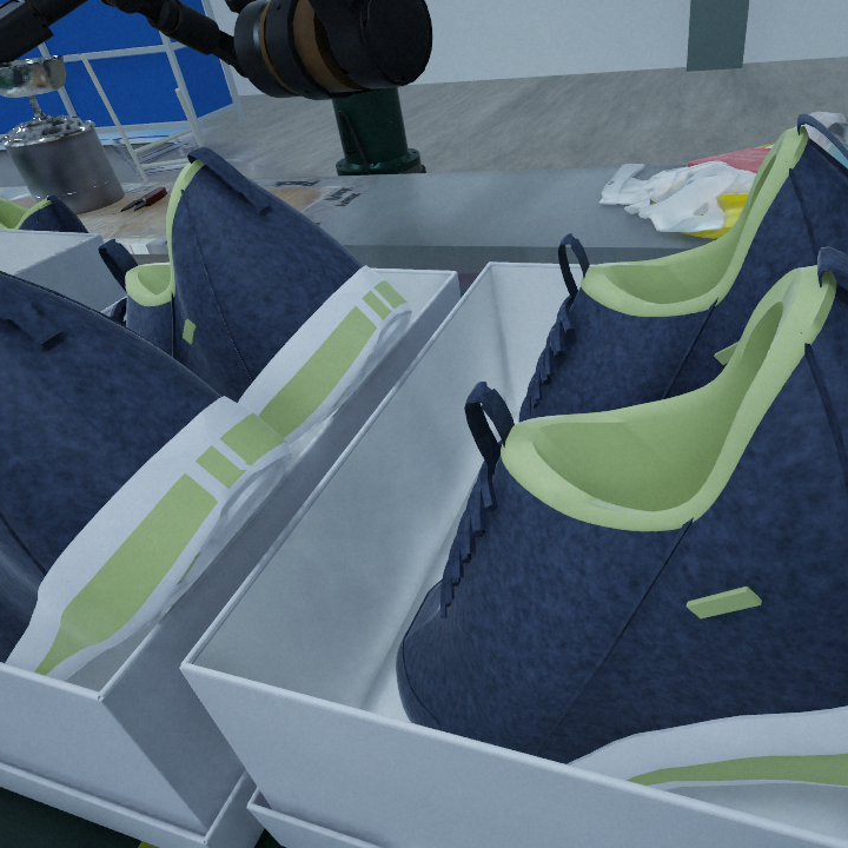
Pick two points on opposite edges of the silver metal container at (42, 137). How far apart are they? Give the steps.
Physical size ≈ 12.8 cm
Opposite edges: (8, 152), (84, 120)
Size in the image = sqrt((84 - 8)^2 + (152 - 120)^2) = 82 px
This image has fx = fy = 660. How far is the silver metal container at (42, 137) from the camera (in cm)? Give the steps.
Distance from the camera = focal length * physical size / size in the image = 660 * 12.8 / 82 = 103.0 cm
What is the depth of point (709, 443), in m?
0.20
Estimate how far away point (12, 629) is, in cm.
26.9
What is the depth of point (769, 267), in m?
0.22
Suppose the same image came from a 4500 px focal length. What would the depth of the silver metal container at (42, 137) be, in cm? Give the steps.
Distance from the camera = focal length * physical size / size in the image = 4500 * 12.8 / 82 = 702.4 cm
